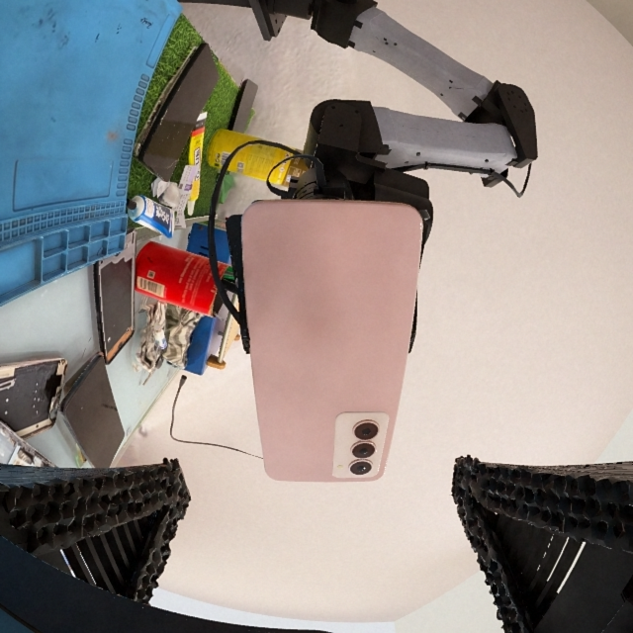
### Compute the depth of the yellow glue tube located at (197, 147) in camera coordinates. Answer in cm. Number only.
36.0

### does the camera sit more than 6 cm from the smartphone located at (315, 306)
Yes.

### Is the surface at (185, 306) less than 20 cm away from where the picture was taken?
No.

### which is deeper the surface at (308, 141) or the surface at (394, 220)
surface at (308, 141)

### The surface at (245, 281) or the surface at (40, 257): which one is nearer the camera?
surface at (245, 281)

